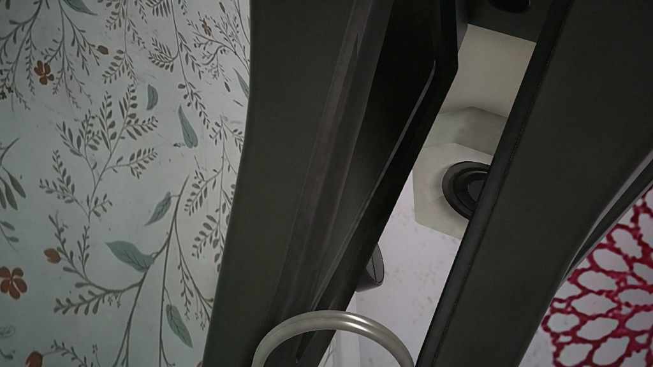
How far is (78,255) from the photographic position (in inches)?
15.92

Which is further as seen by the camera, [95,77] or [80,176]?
[95,77]

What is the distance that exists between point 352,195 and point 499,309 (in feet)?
0.114

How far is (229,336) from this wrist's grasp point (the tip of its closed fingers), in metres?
0.041

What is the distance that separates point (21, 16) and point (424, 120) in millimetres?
373

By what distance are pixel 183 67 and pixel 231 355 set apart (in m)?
0.512

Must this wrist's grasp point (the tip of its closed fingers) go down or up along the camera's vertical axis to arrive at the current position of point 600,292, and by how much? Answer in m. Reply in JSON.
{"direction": "down", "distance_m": 0.036}

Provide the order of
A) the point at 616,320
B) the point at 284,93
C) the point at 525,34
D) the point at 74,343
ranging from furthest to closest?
the point at 616,320, the point at 74,343, the point at 525,34, the point at 284,93

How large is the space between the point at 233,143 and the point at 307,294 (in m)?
0.528

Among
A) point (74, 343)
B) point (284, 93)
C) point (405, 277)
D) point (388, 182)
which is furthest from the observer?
point (405, 277)

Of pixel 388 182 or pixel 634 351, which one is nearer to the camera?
pixel 388 182

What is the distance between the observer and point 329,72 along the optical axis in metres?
0.071

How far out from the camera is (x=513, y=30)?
0.127 metres

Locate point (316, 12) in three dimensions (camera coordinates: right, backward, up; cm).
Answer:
(-0.1, -7.1, 1.6)

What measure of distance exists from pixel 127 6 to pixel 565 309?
40.9 cm

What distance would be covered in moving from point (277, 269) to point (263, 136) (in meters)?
0.013

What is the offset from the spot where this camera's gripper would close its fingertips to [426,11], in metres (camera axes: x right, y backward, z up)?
(0.013, -0.011, 0.074)

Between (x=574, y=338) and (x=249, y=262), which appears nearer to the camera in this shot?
(x=249, y=262)

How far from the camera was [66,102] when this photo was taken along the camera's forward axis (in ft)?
1.427

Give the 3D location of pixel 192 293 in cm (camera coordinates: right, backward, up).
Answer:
(-8.6, -48.6, -7.0)

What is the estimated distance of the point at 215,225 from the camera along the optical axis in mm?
537

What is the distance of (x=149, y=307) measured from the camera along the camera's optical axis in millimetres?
443

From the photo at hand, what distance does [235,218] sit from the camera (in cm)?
7.5

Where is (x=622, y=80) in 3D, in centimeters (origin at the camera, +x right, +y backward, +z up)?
(2.5, -6.4, 0.9)

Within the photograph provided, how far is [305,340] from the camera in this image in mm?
86

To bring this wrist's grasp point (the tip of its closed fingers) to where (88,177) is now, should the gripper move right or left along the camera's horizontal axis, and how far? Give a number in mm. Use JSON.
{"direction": "left", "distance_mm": 135}

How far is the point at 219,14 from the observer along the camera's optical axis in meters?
0.651
